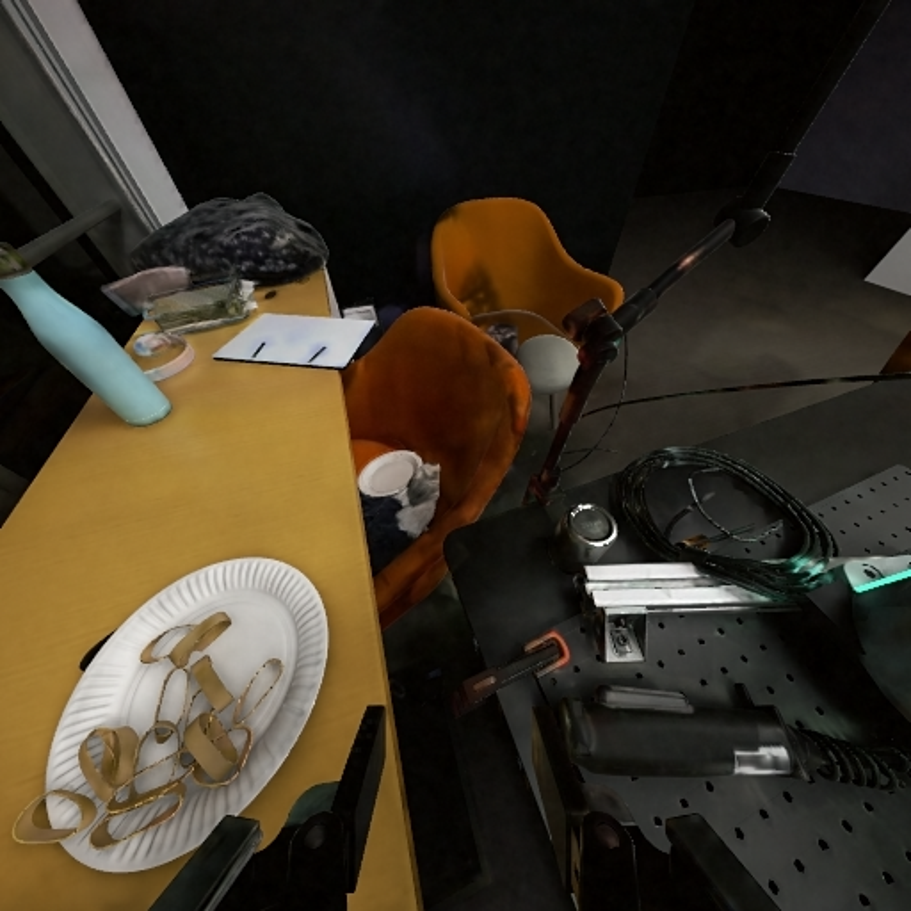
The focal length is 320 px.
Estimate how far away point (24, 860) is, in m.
0.234
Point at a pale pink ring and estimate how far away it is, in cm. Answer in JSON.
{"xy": [184, 360], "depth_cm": 64.8}
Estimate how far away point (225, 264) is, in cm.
86.1
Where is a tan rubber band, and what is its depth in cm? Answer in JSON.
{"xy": [104, 794], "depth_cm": 24.4}
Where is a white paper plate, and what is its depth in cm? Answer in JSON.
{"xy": [298, 637], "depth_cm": 32.3}
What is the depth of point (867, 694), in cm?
27.6
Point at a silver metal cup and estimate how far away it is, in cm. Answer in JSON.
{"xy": [593, 531], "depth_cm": 32.0}
